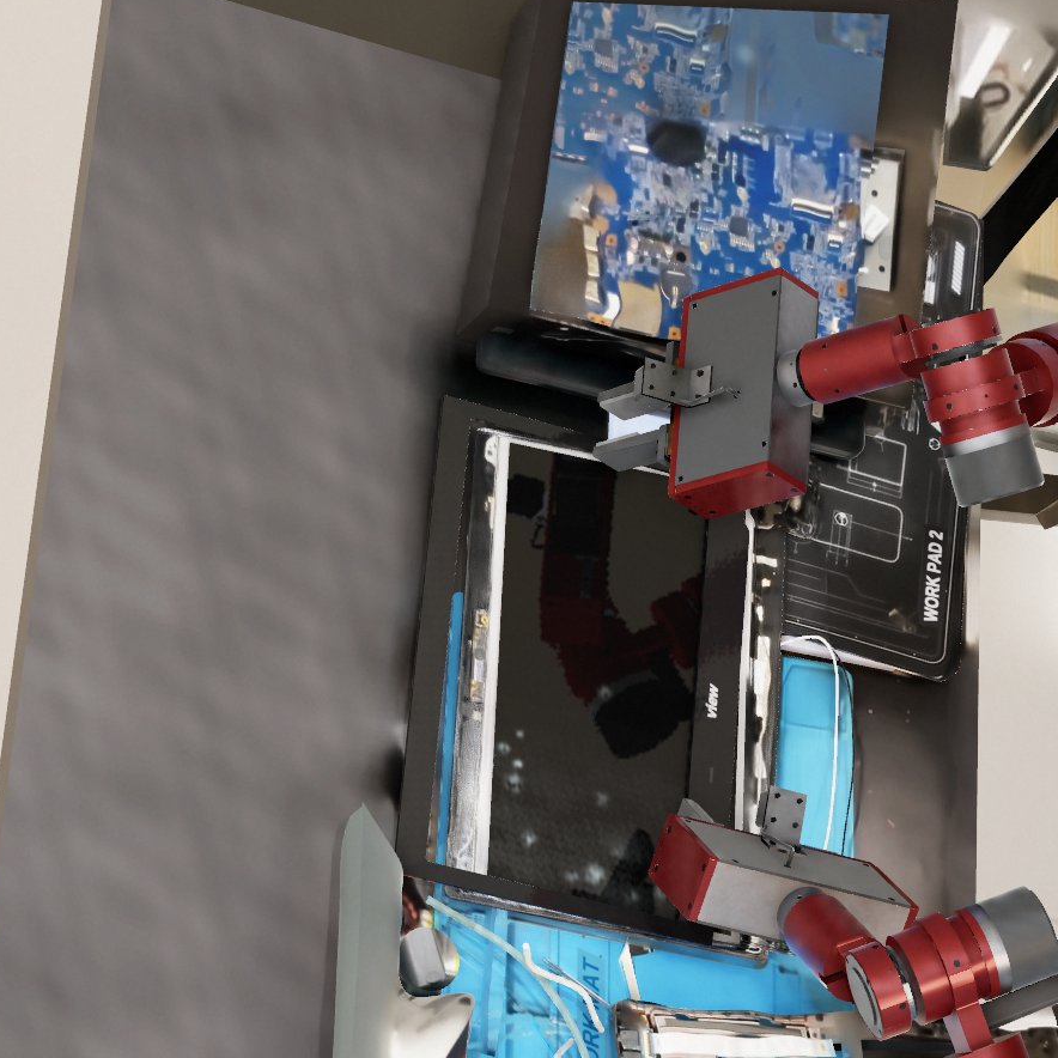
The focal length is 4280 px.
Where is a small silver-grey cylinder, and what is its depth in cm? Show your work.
Location: (418, 961)
Endpoints: (429, 927), (429, 992)
Apparent size = 992 - 927 = 65 px
Real size ≈ 4.2 cm
Distance = focal length × real size / apparent size = 4280 × 4.2 / 65 = 276.6 cm
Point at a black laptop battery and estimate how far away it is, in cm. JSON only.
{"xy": [515, 356], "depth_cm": 292.3}
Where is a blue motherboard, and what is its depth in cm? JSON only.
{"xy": [771, 103], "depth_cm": 303.9}
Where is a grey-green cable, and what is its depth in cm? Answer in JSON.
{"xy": [547, 986], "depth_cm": 276.7}
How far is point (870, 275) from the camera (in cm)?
302.7
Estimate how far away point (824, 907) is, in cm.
264.9
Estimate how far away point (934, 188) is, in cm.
308.1
